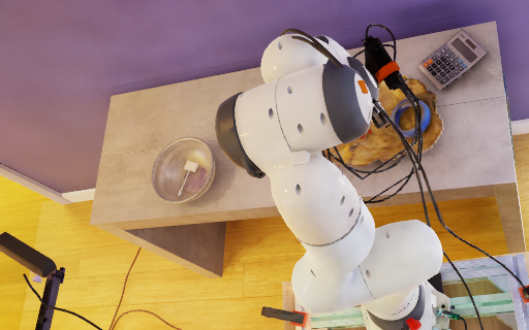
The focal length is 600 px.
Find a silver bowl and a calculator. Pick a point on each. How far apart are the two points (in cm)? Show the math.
Silver bowl: at (173, 165), depth ~ 173.3 cm
Calculator: at (454, 66), depth ~ 150.8 cm
Difference in the image plane ~ 78.3 cm
Depth difference = 173.3 - 150.8 = 22.5 cm
Distance = sqrt(difference in the image plane**2 + depth difference**2) = sqrt(78.3**2 + 22.5**2) = 81.5 cm
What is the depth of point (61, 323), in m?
2.650
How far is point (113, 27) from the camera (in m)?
1.643
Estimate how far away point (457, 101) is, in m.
1.484
